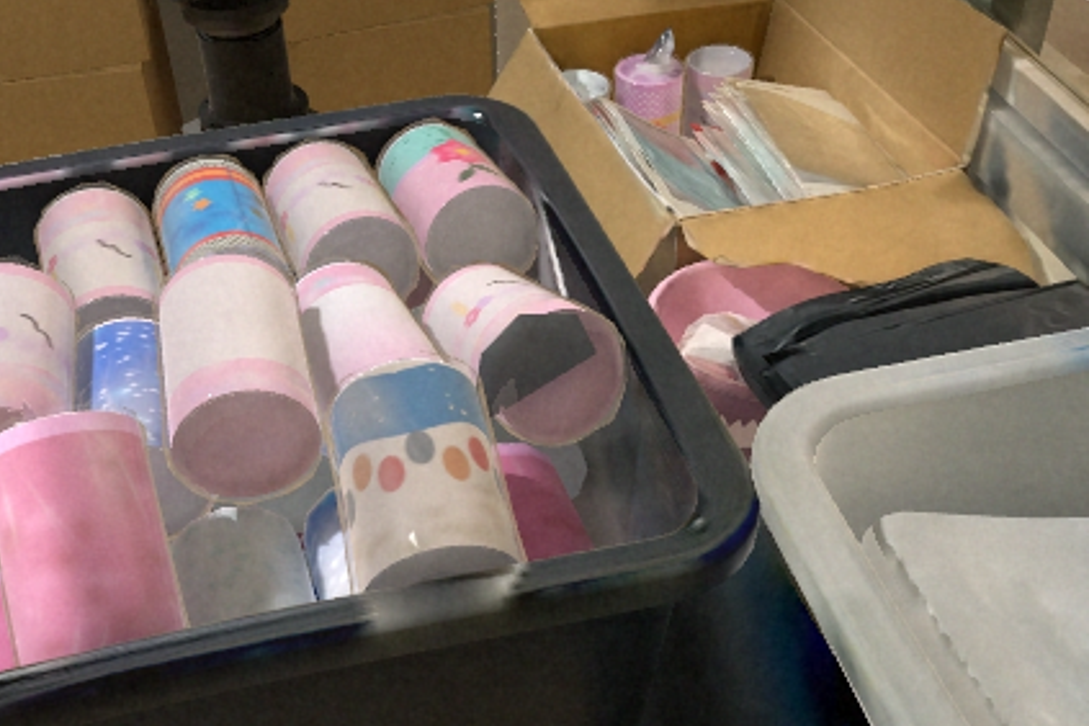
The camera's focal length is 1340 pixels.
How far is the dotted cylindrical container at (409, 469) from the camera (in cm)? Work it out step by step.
Real size ≈ 7.2 cm
Edge pixels: (335, 482), (498, 454)
Apparent size = √((498 − 335)² + (482 − 454)²) = 165 px
Distance = focal length × real size / apparent size = 1340 × 7.2 / 165 = 58.5 cm
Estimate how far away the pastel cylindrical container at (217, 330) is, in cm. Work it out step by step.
Real size ≈ 12.7 cm
Edge pixels: (229, 247), (248, 504)
Apparent size = √((248 − 229)² + (504 − 247)²) = 258 px
Distance = focal length × real size / apparent size = 1340 × 12.7 / 258 = 66.0 cm
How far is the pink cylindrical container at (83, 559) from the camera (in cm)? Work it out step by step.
Real size ≈ 10.2 cm
Edge pixels: (49, 407), (102, 645)
Apparent size = √((102 − 49)² + (645 − 407)²) = 244 px
Distance = focal length × real size / apparent size = 1340 × 10.2 / 244 = 56.0 cm
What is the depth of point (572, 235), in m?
0.720
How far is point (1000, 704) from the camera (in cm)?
50.8
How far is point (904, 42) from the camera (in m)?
1.195
